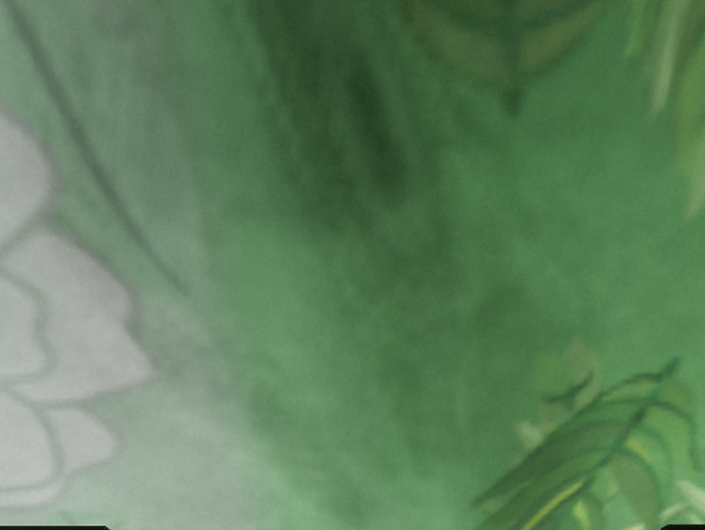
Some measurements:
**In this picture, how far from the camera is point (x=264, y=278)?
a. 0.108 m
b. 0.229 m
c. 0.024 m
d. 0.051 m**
a.

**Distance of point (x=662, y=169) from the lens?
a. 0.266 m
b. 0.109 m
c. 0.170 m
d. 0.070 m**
b.

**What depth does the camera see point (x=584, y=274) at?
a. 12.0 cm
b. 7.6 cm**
a.

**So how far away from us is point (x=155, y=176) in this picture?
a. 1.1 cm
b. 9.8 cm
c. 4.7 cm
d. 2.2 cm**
b.

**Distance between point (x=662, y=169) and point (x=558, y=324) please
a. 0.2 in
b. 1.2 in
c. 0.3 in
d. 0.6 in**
b.

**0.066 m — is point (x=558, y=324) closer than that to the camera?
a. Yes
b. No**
b.

